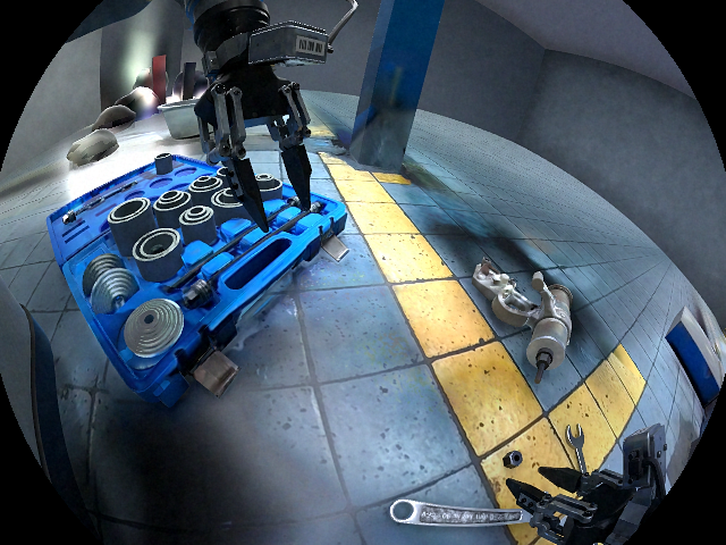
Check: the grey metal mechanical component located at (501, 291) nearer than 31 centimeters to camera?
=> nope
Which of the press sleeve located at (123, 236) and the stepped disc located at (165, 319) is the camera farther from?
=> the press sleeve
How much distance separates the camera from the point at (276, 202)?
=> 48.6 centimeters
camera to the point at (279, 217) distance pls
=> 44.8 centimeters
